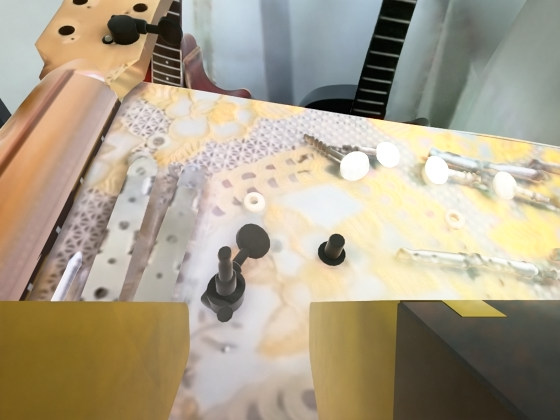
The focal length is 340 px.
Question: Please report the distance between the lens and the spot at column 24, row 219. In m, please. Tell me briefly.
Answer: Roughly 0.148 m from the viewpoint.

Question: Please tell me the depth of the white button tuning peg at column 359, row 164 as seen from the camera. In m, please. Tell me briefly.
Answer: 0.200 m, roughly.

Question: What is the distance between the camera and the spot at column 430, row 349, in m? Answer in a sentence.
Answer: It's about 0.024 m away.

Question: Where along the depth axis is the perforated silver plate at column 101, row 279, counting from the camera, in m? Answer in a sentence.
Answer: It's 0.145 m away.

Question: How far are the long silver rod at column 448, row 257 and the spot at column 430, row 349 from each other, in m? Answer in a sentence.
Answer: My estimate is 0.165 m.

Question: Roughly how far is the white button tuning peg at column 359, row 164 from the black handled screwdriver at column 61, row 288 in the actual scene, in m? Answer in a sentence.
Answer: The distance is about 0.160 m.

Question: What is the depth value of the black handled screwdriver at column 61, row 288, in m? Tell me briefly.
Answer: 0.140 m.

